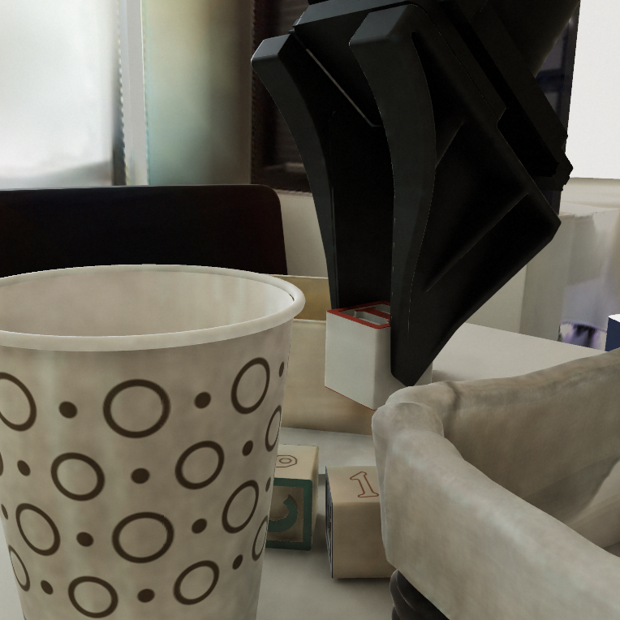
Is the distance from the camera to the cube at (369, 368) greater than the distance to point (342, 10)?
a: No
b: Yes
b
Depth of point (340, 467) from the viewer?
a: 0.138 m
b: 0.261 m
b
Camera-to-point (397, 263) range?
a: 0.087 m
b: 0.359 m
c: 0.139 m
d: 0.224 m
d
